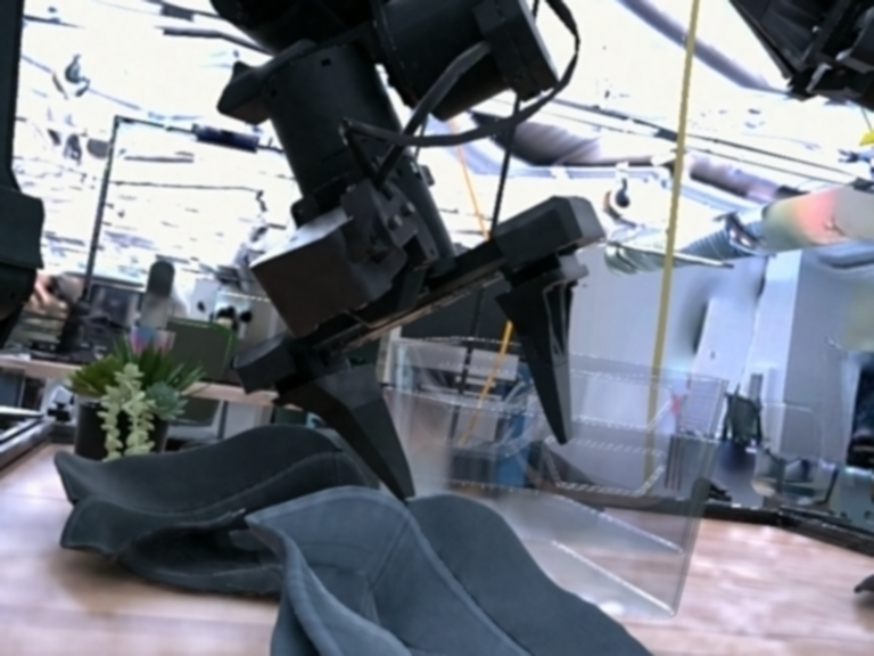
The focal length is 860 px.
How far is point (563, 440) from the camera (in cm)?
37.2
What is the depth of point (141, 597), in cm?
38.5
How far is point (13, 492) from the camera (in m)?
0.57
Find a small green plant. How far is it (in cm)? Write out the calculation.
Location: (146, 372)
Endpoints: (83, 364), (168, 429)
Apparent span = sqrt((168 - 83)^2 + (429 - 364)^2) = 107 px
Actual span: about 9.1 cm
Distance = focal length * actual span / apparent span = 860 * 9.1 / 107 = 73.1 cm
